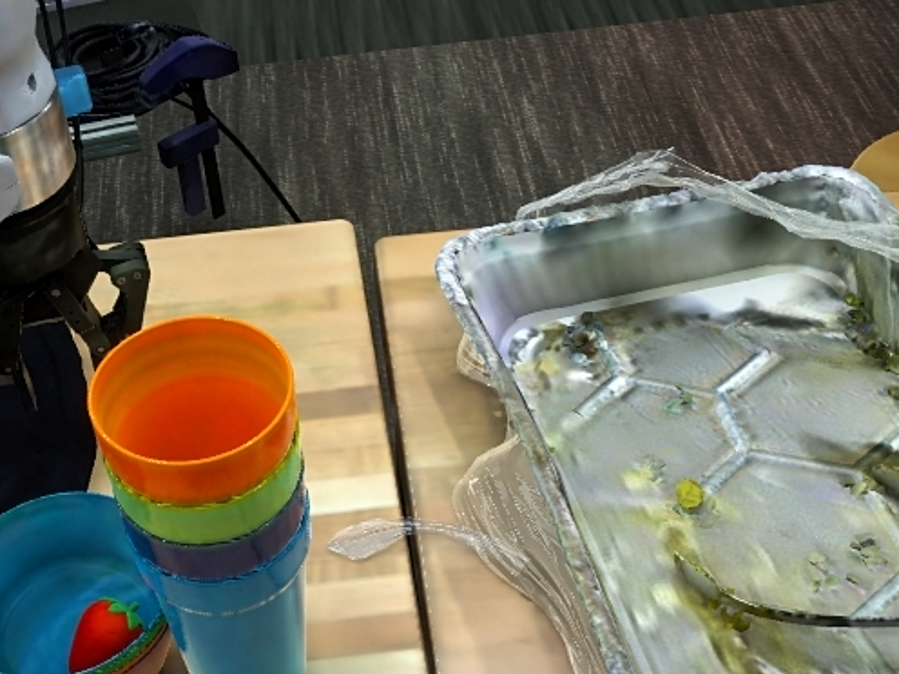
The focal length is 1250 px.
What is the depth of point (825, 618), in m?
0.681
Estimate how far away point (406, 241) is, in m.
0.947
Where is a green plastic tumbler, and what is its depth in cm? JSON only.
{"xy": [238, 519], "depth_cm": 53.7}
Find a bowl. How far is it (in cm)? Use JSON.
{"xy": [145, 667], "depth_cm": 67.0}
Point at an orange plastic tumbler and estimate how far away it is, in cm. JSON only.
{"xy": [227, 414], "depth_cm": 60.0}
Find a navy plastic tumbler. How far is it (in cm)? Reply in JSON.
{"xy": [241, 558], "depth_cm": 55.7}
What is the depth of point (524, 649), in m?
0.707
